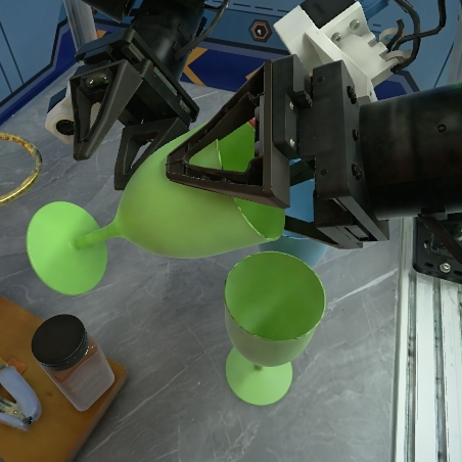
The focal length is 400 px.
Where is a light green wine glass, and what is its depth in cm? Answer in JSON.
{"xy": [262, 294], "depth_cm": 39.6}
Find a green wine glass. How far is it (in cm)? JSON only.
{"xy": [83, 253], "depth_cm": 31.7}
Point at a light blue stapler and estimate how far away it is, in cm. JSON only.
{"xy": [26, 407], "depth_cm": 37.8}
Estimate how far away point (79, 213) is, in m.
0.331
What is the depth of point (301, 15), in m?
0.240
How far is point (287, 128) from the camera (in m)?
0.170
